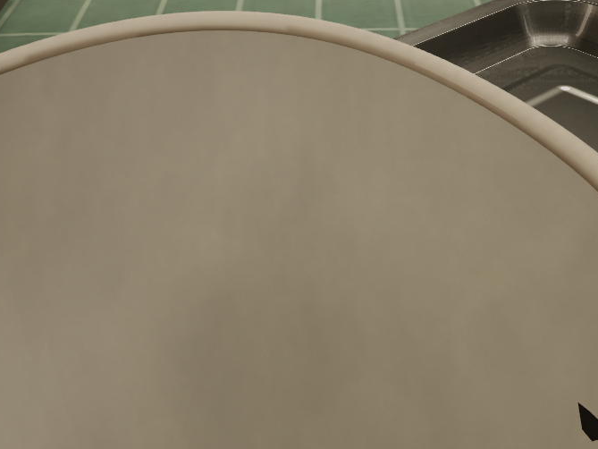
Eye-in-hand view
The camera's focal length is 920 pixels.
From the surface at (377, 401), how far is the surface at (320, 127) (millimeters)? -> approx. 35 mm
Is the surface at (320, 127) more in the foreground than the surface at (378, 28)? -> yes
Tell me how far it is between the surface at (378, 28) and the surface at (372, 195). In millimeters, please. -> approx. 344 mm
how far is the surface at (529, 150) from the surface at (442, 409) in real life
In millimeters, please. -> approx. 35 mm
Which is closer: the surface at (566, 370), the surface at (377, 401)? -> the surface at (566, 370)
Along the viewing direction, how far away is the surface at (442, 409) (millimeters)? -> approx. 101 mm
